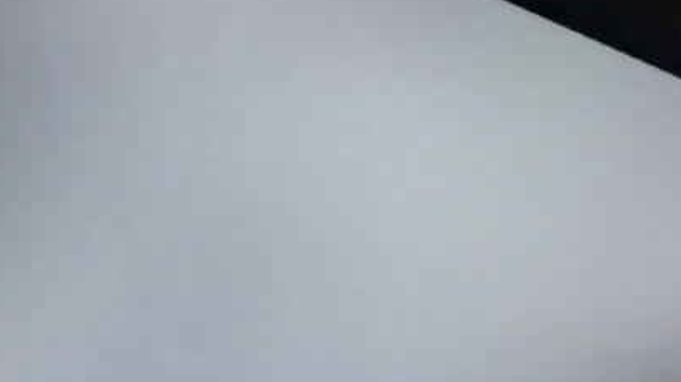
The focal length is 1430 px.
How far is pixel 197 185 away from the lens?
16.0 centimetres

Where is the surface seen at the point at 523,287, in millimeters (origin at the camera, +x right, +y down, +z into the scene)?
(20, 10, 154)

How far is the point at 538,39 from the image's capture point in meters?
0.171

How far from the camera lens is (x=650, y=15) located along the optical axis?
181 millimetres

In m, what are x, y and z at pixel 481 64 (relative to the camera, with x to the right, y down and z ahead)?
(0.017, -0.015, 0.169)

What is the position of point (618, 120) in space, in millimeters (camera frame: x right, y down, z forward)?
(32, -8, 165)

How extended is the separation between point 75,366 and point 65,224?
1.7 centimetres

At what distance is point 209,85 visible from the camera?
167mm

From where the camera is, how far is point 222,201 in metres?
0.159

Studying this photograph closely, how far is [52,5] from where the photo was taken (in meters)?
0.173

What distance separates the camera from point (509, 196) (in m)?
0.160

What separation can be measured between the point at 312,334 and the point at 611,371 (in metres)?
0.031

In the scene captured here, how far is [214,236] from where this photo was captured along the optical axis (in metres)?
0.157

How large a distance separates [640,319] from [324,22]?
2.03 inches

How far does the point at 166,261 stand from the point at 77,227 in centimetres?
1.1

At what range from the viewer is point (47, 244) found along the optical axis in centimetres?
15.6

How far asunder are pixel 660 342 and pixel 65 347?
2.47 inches
